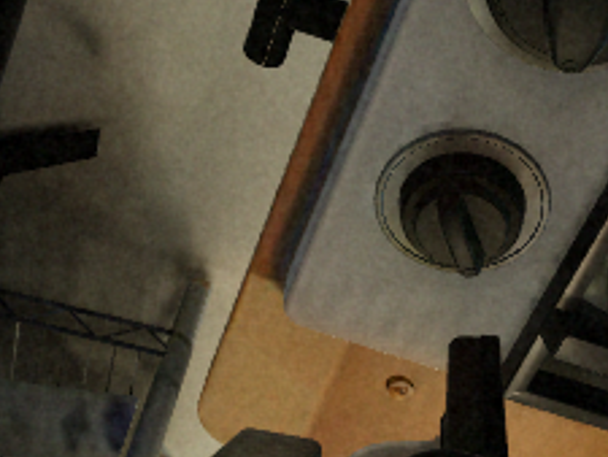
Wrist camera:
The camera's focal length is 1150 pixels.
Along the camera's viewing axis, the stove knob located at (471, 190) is 30.8 cm out.
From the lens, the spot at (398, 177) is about 32.1 cm away.
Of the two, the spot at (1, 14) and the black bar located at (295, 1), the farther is the spot at (1, 14).
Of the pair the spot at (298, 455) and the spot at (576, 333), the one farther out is the spot at (576, 333).
